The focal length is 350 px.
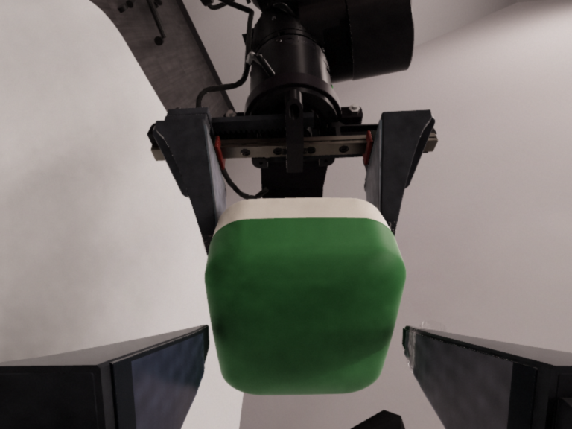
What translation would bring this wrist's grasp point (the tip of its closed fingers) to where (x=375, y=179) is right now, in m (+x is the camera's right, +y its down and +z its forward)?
(0.037, -0.071, 0.023)

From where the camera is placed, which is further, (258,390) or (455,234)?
(455,234)

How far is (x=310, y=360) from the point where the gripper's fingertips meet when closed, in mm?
13

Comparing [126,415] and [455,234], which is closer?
[126,415]

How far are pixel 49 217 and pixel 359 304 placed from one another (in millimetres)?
221

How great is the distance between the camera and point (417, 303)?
845mm

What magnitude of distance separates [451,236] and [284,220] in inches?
38.08

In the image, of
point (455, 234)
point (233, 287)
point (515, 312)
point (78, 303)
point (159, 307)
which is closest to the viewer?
point (233, 287)

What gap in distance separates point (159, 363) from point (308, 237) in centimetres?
6.9

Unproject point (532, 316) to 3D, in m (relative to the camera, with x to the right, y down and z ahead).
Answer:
(0.502, 0.207, 0.706)

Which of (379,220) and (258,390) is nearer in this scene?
(379,220)

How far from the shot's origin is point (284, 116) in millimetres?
201

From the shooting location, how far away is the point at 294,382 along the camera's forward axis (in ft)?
0.549

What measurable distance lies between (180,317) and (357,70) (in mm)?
278

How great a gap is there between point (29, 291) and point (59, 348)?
4.0 centimetres

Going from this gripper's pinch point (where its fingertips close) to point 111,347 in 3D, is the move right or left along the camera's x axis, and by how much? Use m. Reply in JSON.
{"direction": "left", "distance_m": 0.059}

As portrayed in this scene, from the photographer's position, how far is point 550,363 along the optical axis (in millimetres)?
80

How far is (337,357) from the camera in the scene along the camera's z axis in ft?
0.510

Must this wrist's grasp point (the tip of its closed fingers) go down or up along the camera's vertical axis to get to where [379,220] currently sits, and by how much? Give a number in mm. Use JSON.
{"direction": "up", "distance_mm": 50}

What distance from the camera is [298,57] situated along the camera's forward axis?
21.6cm

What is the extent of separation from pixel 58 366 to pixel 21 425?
0.017 m

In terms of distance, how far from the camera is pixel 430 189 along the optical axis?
4.023ft

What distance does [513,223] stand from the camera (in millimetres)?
936

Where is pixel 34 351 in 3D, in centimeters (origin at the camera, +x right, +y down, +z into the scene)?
(-14.5, 7.9, 19.9)

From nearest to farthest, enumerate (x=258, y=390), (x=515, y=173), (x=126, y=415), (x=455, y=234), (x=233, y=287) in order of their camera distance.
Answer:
(x=126, y=415)
(x=233, y=287)
(x=258, y=390)
(x=455, y=234)
(x=515, y=173)

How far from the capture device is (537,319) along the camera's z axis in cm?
69.6

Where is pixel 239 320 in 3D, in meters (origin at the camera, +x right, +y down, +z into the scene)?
(-0.019, 0.044, 0.144)
